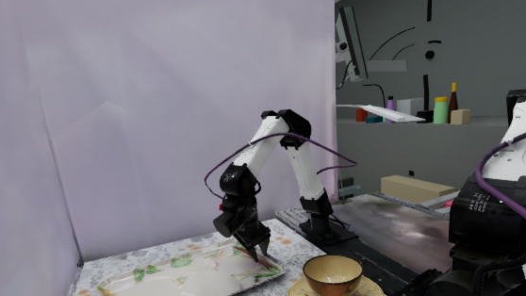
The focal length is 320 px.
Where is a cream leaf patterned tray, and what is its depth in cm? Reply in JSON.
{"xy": [196, 283], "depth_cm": 85.5}
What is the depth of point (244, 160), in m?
0.80
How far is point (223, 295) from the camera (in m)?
0.79
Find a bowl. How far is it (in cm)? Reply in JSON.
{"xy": [323, 274], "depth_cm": 77.0}
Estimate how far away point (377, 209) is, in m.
1.28
